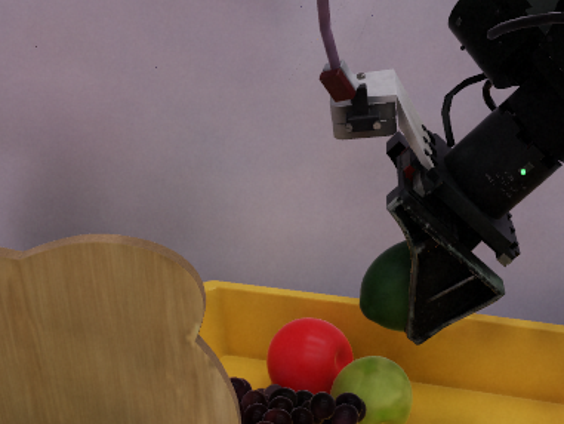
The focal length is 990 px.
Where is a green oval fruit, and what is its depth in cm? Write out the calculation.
Pixel: (393, 289)
Endpoints: (381, 325), (388, 247)
Apparent span = sqrt((388 - 381)**2 + (325 - 247)**2) = 78 px
Real span ~ 5.5 cm
Depth = focal length * real span / apparent span = 990 * 5.5 / 78 = 69.8 cm
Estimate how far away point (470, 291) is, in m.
0.67
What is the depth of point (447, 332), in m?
0.84
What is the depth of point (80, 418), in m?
0.60
